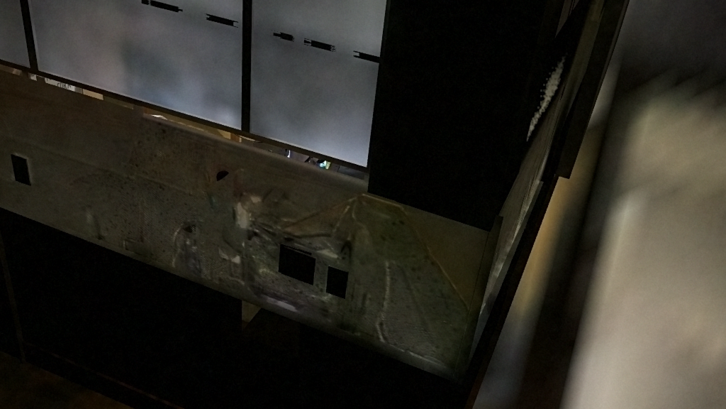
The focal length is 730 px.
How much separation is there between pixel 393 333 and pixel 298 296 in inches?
13.81

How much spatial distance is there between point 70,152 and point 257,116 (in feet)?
2.715

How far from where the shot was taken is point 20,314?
320.6cm

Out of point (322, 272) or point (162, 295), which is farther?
point (162, 295)

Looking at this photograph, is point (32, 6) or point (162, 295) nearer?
point (32, 6)

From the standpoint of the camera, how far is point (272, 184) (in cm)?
230.5

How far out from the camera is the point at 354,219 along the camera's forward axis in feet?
7.360

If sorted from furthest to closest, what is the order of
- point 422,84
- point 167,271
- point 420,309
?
point 167,271 → point 420,309 → point 422,84

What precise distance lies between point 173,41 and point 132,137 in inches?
16.52

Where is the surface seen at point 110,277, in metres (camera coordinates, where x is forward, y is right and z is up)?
(2.836, -0.978, -0.282)

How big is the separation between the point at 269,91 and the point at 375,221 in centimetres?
49.7

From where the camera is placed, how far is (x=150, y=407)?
3.146 m

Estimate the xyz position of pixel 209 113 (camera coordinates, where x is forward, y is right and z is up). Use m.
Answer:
(2.266, -0.476, 0.280)

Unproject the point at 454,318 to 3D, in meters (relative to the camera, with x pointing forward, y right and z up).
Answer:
(2.276, 0.284, -0.354)

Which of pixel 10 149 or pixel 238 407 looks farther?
pixel 238 407

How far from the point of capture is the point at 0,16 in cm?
240.8

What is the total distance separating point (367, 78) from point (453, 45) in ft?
0.925

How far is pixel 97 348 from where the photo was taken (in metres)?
3.103

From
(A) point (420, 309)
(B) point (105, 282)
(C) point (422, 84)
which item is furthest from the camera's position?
(B) point (105, 282)

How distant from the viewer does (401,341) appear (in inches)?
94.90

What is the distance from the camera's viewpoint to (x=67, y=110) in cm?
250.4

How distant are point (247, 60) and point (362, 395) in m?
1.237

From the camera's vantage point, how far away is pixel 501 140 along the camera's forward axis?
74.25 inches
